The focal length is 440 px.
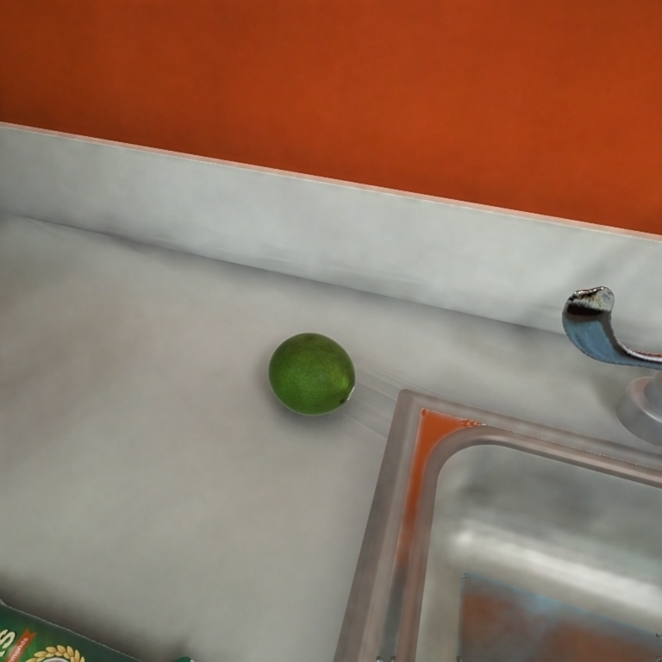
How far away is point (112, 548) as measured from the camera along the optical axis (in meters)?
0.240

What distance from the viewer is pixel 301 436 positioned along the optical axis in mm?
306

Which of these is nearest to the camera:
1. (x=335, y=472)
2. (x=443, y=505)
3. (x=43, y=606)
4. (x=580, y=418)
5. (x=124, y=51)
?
(x=43, y=606)

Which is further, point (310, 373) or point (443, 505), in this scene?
point (443, 505)

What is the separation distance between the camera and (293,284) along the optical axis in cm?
45.4

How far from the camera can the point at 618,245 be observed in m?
0.357

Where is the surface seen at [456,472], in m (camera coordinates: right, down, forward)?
(0.095, 0.108, 0.336)

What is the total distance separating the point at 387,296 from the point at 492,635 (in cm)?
29.2

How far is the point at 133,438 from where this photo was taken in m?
0.296

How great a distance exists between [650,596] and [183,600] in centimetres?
34.7

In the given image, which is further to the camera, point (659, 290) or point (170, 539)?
point (659, 290)

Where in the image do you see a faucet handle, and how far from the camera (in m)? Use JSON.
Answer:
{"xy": [579, 309], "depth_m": 0.280}

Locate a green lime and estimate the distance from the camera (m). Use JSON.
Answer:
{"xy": [307, 379], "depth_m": 0.285}

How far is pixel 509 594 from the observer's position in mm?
341

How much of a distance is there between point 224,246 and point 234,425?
0.747ft

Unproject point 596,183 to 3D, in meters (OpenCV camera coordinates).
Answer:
(0.208, -0.116, 0.347)

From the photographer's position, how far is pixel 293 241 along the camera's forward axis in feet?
1.450

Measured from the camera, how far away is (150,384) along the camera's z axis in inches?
13.19

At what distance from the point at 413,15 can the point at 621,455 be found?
1.131ft
